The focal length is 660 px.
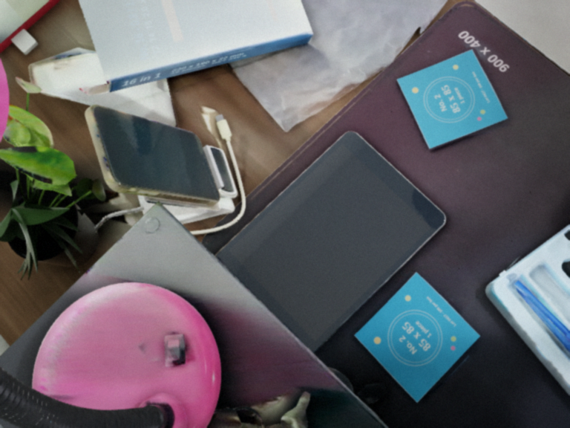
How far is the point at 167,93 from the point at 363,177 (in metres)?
0.234

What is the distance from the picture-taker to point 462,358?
0.629m

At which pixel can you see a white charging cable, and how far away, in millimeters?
(226, 134), 707 millimeters

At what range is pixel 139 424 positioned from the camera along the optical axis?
382 millimetres

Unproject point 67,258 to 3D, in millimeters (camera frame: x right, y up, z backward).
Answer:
(-213, -44, -645)

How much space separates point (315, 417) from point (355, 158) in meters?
0.296

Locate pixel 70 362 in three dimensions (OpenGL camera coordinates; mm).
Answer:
(-151, -105, -464)

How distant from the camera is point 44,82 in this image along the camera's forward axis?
0.701 m

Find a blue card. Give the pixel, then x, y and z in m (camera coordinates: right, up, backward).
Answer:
[407,328], at (0.118, -0.111, -0.638)

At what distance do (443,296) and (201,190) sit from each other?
0.259 m

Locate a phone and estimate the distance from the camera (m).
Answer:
(133, 154), 0.582 m

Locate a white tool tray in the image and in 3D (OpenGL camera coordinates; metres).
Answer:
[548,270], at (0.252, -0.054, -0.631)

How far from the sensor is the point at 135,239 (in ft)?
1.697

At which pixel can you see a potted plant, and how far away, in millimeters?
[56, 229], 597 millimeters

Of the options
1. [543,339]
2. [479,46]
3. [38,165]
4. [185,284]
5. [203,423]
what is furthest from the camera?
[479,46]

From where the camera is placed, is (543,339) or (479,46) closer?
(543,339)

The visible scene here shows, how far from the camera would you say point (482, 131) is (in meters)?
0.685

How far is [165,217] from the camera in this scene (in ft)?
1.705

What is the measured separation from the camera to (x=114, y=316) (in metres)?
0.470

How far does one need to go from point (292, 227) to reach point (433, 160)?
0.162 metres

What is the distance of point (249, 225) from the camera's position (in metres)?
0.674

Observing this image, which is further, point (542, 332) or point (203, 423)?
point (542, 332)

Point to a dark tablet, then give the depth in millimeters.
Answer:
(324, 227), 666 millimeters
